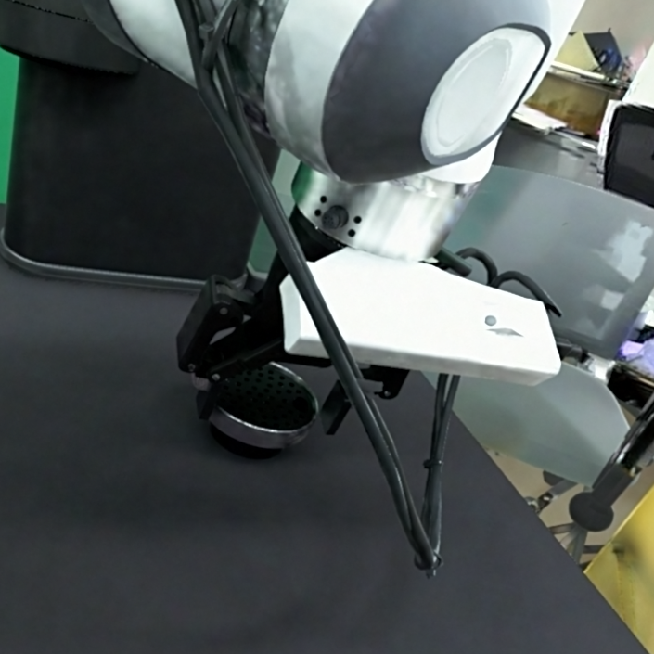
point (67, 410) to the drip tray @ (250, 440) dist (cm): 13.3
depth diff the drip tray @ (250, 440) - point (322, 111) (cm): 23.5
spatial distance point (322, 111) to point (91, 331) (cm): 39.0
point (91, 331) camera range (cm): 53.3
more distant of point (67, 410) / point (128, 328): point (128, 328)
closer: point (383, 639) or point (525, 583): point (383, 639)
